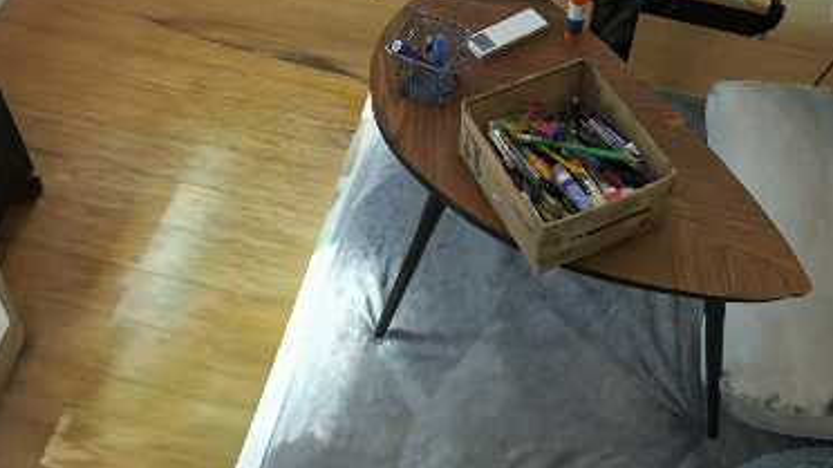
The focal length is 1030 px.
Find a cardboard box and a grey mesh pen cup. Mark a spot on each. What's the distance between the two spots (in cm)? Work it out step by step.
Cardboard box: pixel (491, 173), depth ≈ 135.4 cm
Grey mesh pen cup: pixel (415, 92), depth ≈ 154.7 cm
Difference across the image ≈ 15.3 cm
Depth difference = 154.7 - 135.4 = 19.3 cm
Straight-line distance = √(difference across the image² + depth difference²) = √(15.3² + 19.3²) = 24.6 cm
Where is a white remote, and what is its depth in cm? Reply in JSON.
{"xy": [495, 32], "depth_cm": 161.2}
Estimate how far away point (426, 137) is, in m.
1.492
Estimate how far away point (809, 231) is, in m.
1.728
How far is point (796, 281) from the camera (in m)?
1.333
